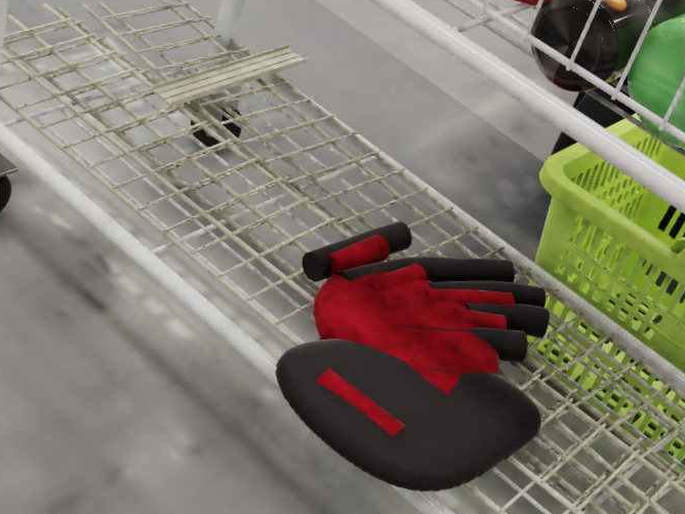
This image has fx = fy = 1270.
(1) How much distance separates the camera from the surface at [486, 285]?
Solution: Looks like 86.4cm.
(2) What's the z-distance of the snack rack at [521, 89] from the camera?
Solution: About 61.1cm.
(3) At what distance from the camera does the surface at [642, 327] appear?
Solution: Close to 95.1cm.
